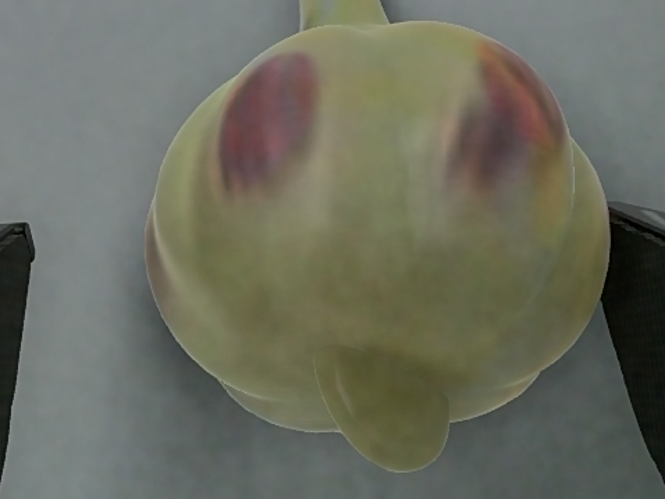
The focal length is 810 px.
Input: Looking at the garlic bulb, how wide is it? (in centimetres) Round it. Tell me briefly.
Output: Around 5 centimeters, I'd say.
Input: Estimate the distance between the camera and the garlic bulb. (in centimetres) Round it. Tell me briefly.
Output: Around 9 centimeters.
